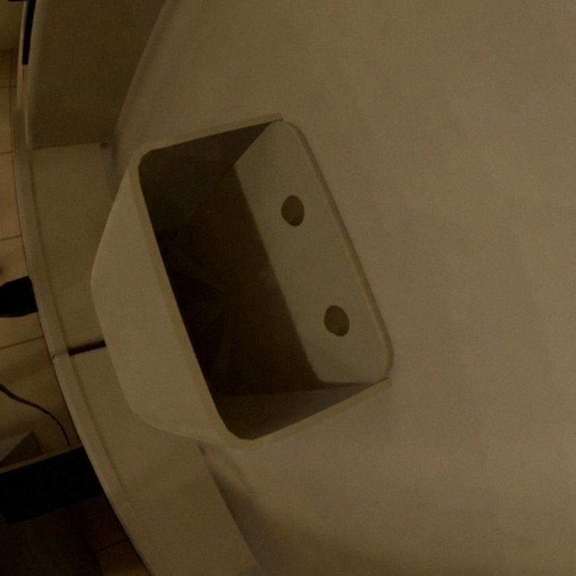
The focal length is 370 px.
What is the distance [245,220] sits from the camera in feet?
0.24

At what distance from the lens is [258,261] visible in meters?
0.07

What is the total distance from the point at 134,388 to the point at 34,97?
103mm

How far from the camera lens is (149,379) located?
6.7 centimetres

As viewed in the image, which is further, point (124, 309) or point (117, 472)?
point (117, 472)

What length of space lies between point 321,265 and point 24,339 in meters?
1.39

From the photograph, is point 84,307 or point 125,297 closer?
point 125,297

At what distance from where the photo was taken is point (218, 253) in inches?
3.36

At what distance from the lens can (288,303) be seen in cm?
7.0

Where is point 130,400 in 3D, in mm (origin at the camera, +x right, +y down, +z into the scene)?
(-42, 31, 91)

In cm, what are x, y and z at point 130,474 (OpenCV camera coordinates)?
(-6.1, 7.4, 12.4)

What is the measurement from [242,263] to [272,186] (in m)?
0.02

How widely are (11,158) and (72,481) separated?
1611 millimetres

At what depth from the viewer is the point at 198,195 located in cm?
8.1

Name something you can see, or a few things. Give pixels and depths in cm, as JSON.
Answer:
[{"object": "black charger plug", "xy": [7, 485], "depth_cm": 10.4}, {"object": "wall switch box", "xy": [76, 7], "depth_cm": 7.0}, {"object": "black plug cord", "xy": [13, 293], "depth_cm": 13.8}, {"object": "white wall remote holder", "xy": [297, 334], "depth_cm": 7.0}]

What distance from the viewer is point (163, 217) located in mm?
85

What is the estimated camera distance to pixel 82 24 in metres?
0.08
